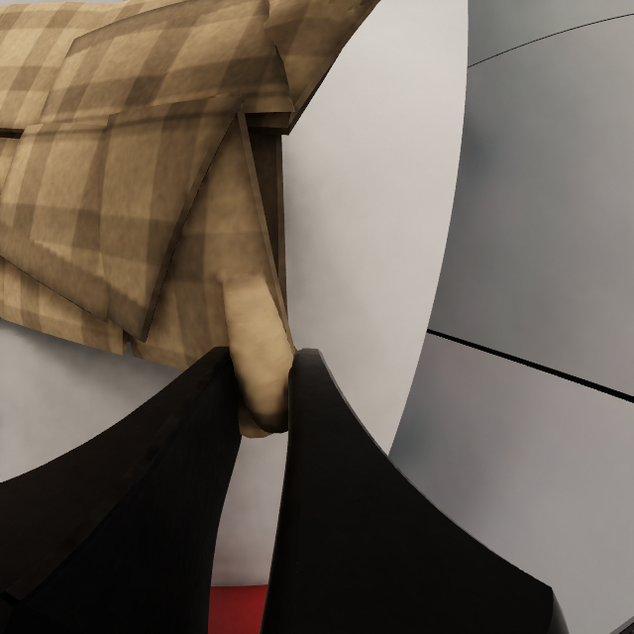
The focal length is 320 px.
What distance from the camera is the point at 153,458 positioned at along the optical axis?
3.6 cm

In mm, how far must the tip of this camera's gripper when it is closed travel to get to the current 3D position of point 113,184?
80

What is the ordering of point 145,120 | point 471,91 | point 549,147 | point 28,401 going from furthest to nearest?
point 471,91 → point 549,147 → point 28,401 → point 145,120

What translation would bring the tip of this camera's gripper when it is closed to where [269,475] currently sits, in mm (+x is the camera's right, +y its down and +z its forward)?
(-17, 84, 101)

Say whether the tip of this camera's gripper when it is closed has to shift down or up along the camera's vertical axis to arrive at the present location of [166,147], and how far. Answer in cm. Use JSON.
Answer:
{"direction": "up", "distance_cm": 6.4}

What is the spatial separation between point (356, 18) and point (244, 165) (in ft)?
0.201

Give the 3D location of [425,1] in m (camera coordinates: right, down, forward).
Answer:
(0.092, -0.267, 0.162)

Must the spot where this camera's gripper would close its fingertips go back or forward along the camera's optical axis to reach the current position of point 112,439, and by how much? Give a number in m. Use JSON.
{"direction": "back", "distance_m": 0.042}

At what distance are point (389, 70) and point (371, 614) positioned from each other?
0.789ft

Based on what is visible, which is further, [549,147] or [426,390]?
[426,390]

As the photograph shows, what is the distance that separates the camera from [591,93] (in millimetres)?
182

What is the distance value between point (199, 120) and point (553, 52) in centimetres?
43.2

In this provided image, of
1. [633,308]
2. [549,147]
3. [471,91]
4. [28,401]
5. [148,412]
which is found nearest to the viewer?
[148,412]

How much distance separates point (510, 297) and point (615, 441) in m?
0.188

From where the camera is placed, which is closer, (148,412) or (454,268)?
(148,412)

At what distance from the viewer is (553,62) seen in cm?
21.2

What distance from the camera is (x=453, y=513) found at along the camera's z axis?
11.21 inches

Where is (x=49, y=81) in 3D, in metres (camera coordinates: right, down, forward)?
(-0.126, -0.111, 0.081)

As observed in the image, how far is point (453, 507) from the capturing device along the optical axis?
0.945ft

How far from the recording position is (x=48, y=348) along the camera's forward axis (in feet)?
0.381

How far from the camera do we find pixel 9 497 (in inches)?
0.78

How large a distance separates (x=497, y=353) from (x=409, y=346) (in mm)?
178

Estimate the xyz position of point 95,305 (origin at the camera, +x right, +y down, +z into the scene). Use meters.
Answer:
(-0.078, -0.004, 0.093)

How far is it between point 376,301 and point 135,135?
153 mm

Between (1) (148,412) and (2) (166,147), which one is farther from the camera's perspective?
(2) (166,147)

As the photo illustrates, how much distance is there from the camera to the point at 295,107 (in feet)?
0.250

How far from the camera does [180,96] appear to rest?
0.255 feet
